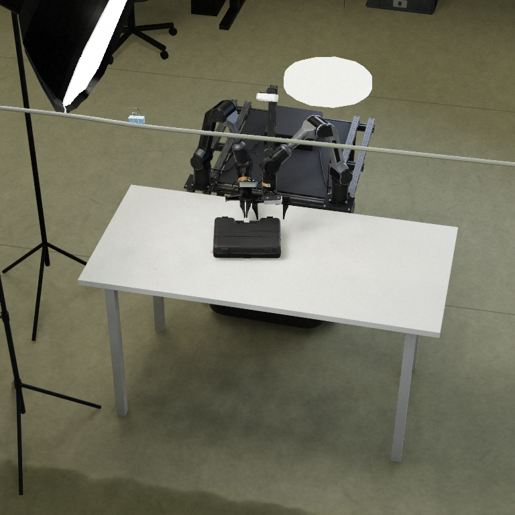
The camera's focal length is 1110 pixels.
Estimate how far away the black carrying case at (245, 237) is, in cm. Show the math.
True span ≈ 27.0 cm
Opposite edges: (213, 237), (280, 237)
Span in pixels = 280 - 213 = 67 px
Depth = focal length * true span / span in pixels = 1110 * 27.0 / 67 = 447.3 cm
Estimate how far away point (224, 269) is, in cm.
434.6
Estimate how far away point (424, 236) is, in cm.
453.6
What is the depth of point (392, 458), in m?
4.544
